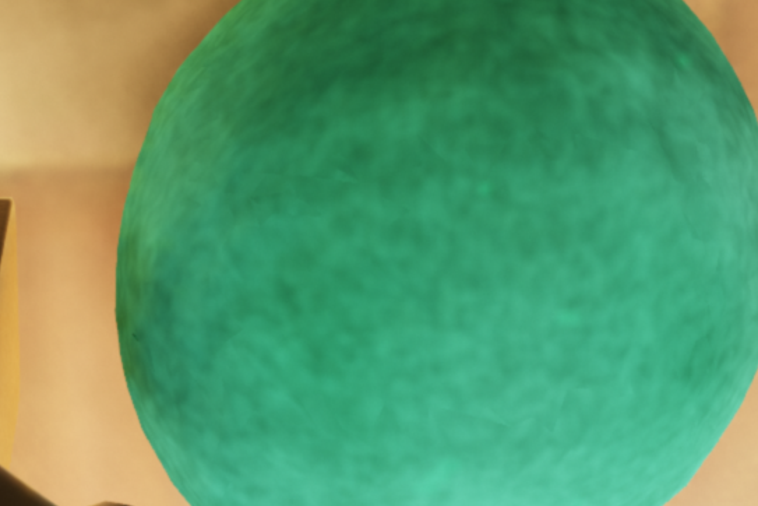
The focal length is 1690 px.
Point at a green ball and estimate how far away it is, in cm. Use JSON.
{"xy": [436, 362], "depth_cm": 13.3}
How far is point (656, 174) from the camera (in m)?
0.14
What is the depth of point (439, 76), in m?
0.14
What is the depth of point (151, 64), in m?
0.19
